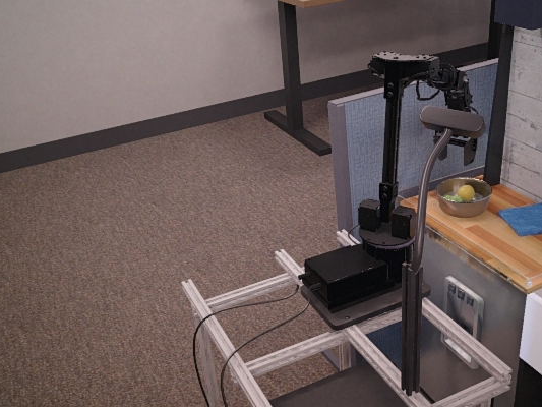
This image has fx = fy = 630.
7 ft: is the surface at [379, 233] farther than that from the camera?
no
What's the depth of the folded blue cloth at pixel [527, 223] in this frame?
4.2 ft.
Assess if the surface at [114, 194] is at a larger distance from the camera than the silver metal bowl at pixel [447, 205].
yes
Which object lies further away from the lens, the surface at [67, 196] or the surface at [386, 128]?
That would be the surface at [67, 196].
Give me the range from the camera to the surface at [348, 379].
Close to 3.5 ft.
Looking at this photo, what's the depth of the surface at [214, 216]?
Looks like 8.4 ft.
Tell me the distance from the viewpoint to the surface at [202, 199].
About 8.8 ft from the camera.
